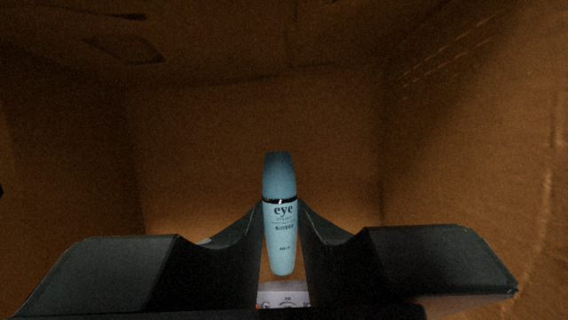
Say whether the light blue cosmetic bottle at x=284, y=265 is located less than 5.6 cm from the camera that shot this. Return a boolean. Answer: False
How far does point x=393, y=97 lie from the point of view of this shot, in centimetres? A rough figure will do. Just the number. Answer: 13
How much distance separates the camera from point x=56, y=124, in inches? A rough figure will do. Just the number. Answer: 4
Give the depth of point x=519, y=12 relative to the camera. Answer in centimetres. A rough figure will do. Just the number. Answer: 6
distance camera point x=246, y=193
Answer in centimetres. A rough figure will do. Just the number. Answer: 16
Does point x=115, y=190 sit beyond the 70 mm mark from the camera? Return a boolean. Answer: True
